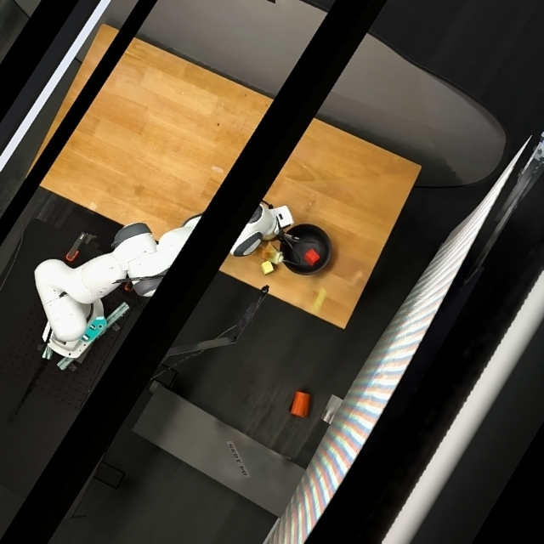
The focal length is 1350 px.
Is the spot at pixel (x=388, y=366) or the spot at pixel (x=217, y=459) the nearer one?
spot at pixel (x=388, y=366)
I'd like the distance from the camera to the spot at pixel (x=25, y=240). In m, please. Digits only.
4.50
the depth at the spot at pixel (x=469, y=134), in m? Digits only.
4.34
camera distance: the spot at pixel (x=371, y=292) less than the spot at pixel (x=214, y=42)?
nope
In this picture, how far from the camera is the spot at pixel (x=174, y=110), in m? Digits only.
4.59
